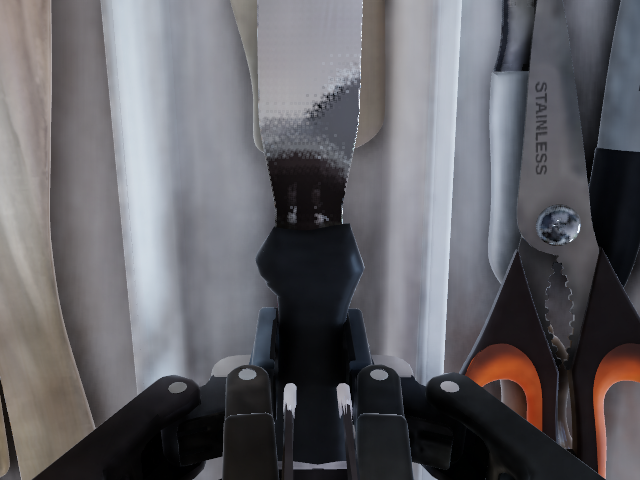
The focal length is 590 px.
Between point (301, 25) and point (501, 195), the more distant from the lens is point (501, 195).
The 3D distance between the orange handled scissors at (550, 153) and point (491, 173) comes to 23 mm.
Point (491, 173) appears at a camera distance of 219 mm.
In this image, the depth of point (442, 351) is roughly 192 mm.
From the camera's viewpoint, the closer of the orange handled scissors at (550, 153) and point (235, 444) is point (235, 444).
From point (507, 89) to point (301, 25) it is 84 mm.
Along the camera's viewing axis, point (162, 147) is 197 mm out.
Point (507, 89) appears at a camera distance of 209 mm.
